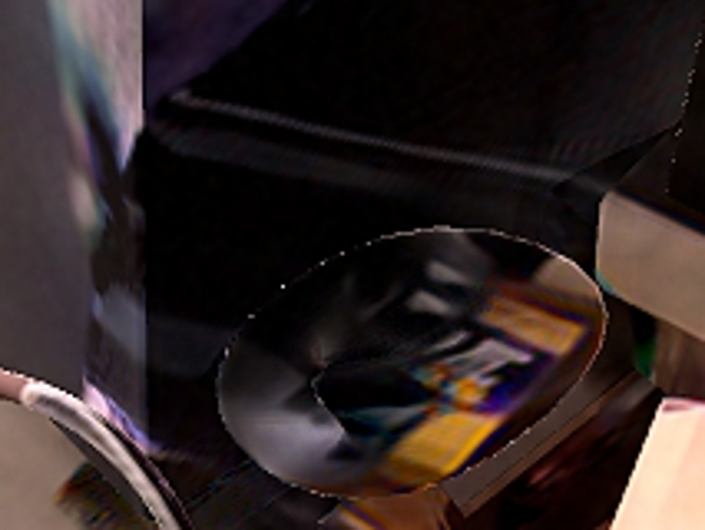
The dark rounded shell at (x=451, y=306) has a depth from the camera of 52.8 cm.
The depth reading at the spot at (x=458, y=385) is 49.9 cm.
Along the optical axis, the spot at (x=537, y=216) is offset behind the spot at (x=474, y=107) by 9.7 cm.
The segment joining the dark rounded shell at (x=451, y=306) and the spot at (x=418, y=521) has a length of 8.4 cm.
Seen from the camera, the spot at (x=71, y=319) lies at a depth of 52.5 cm.
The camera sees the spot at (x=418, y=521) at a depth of 52.5 cm.
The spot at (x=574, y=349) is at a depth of 54.9 cm.
